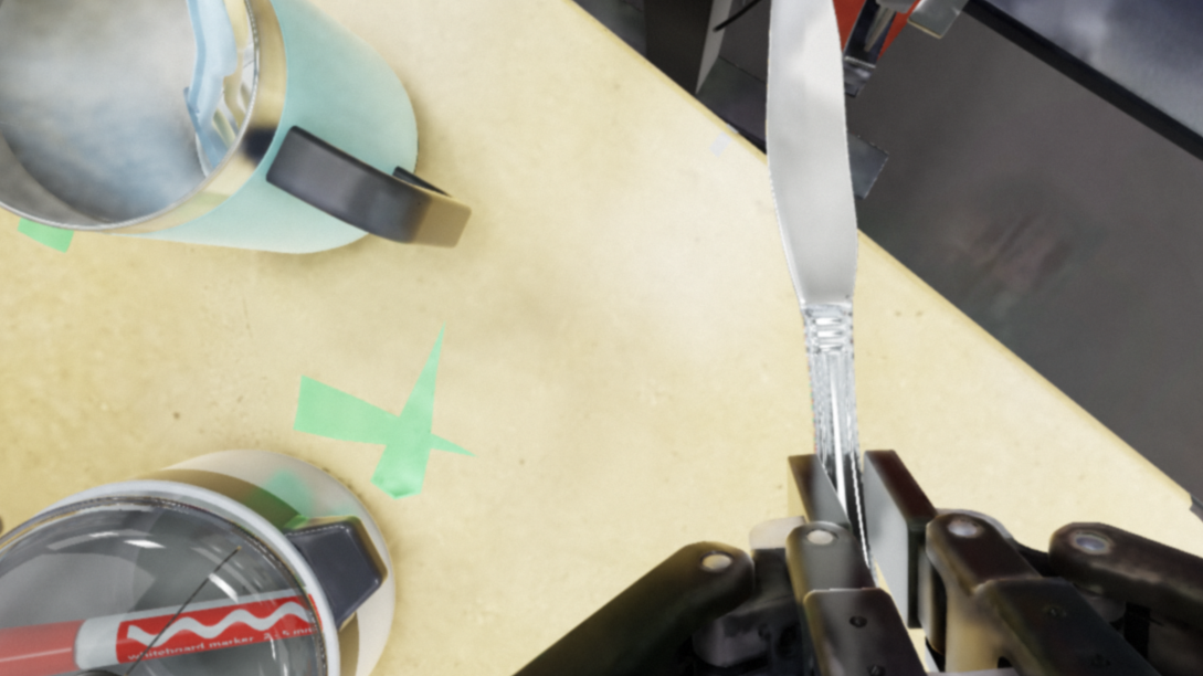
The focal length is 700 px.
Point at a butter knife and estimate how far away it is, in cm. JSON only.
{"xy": [811, 170], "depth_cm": 18.0}
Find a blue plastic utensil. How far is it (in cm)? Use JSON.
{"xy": [219, 48], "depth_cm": 15.9}
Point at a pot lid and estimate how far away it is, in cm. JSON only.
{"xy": [137, 640], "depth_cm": 21.4}
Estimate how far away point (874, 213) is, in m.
1.017
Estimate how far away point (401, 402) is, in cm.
29.1
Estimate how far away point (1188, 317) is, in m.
1.032
